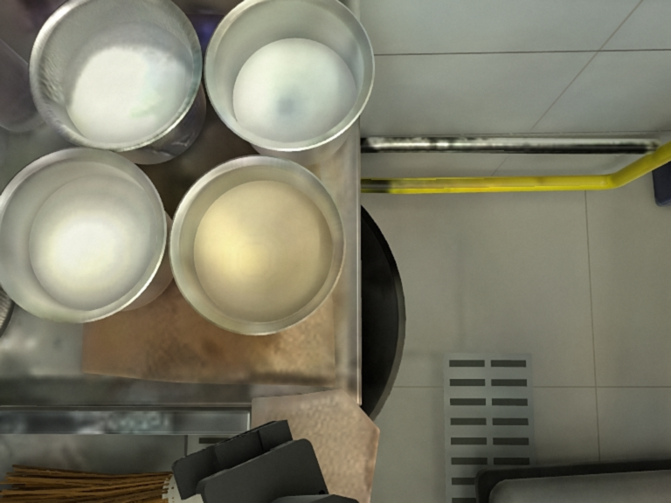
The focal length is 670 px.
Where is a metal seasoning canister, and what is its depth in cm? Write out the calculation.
Location: (100, 85)
Edge pixels: (29, 82), (201, 82)
Size in pixels = 201 − 29 = 172 px
True size ≈ 12.7 cm
Depth = focal length × true size ÷ size in pixels = 670 × 12.7 ÷ 172 = 49.5 cm
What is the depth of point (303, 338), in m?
0.550
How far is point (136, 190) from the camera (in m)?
0.510
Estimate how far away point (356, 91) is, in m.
0.539
